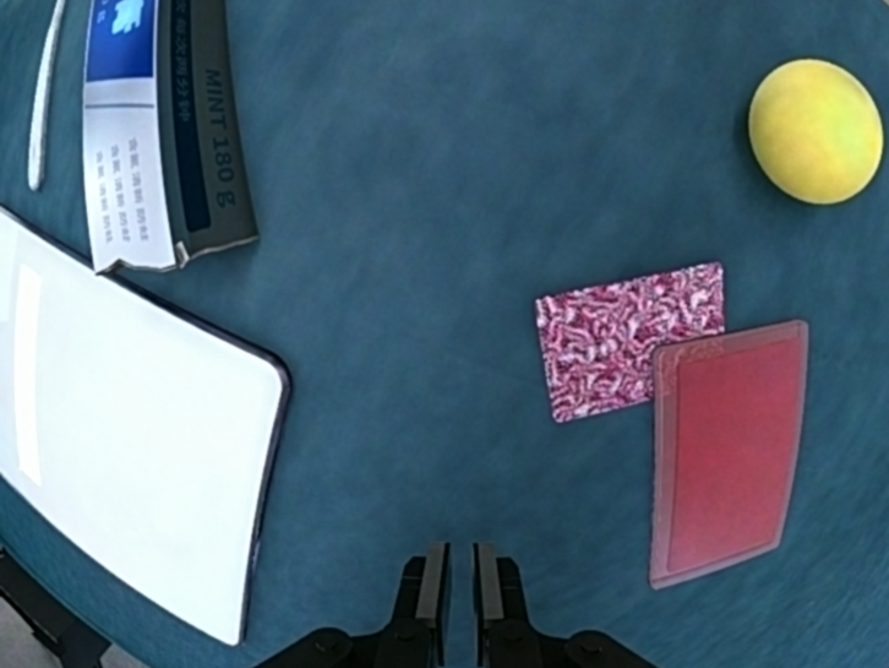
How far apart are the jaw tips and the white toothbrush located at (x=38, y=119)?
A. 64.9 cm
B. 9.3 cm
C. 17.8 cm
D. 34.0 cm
D. 34.0 cm
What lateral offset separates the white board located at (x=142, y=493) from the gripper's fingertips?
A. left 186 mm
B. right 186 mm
A. left 186 mm
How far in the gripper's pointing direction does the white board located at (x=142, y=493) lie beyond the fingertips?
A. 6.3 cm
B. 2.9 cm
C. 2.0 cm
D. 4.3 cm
A. 6.3 cm
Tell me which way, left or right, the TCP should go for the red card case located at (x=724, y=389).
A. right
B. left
A. right
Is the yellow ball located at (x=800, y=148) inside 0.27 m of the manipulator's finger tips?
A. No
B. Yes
B. Yes
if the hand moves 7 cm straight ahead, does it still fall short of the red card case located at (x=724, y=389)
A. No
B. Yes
A. No
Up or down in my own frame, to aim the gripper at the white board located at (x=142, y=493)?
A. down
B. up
A. down
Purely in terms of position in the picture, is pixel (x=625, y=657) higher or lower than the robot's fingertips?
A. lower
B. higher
A. lower
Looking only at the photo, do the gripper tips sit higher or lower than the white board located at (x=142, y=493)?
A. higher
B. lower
B. lower
